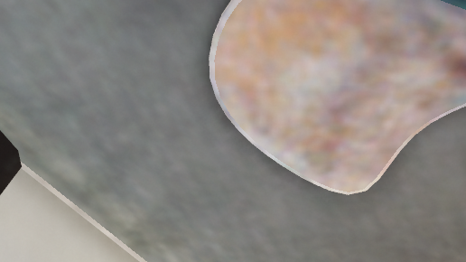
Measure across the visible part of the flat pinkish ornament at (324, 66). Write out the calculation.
True span ≈ 5.6 cm
Opposite edges: (214, 31), (456, 109)
Span in pixels = √((456 - 214)² + (109 - 31)²) = 254 px
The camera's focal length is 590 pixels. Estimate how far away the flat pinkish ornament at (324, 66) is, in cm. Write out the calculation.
Distance = focal length × true span / span in pixels = 590 × 5.6 / 254 = 13.0 cm
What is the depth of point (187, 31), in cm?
13.2
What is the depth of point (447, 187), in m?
0.150
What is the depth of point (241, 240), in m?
0.171
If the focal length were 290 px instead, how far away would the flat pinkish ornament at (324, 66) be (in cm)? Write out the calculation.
Distance = focal length × true span / span in pixels = 290 × 5.6 / 254 = 6.4 cm
